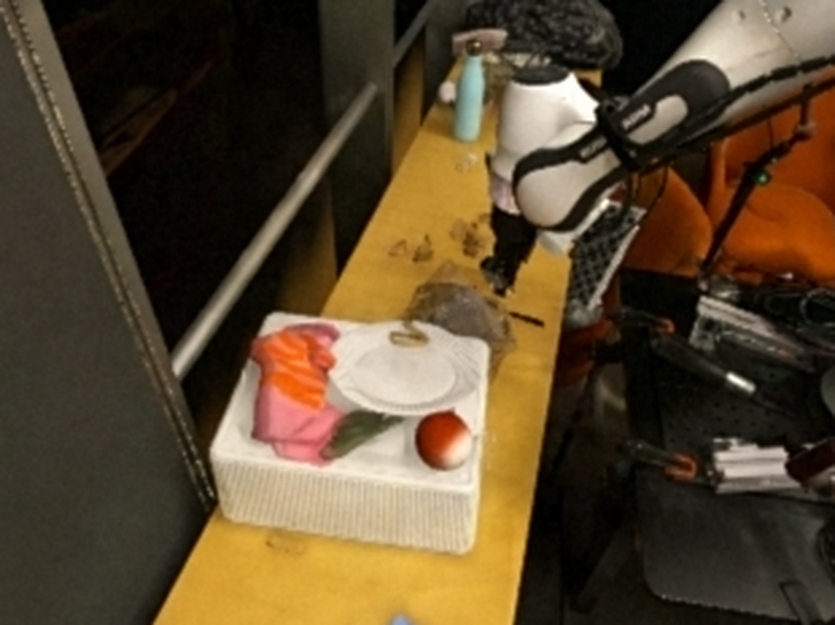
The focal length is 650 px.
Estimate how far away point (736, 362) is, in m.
1.036
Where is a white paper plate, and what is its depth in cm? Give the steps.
Position in the image: (429, 381)
Edge pixels: (334, 367), (482, 367)
Size in the image = 482 - 334 = 148 px
Real size: about 21.4 cm
Distance = focal length * real size / size in the image = 650 * 21.4 / 148 = 94.0 cm
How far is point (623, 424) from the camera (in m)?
2.000
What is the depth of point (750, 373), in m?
1.021
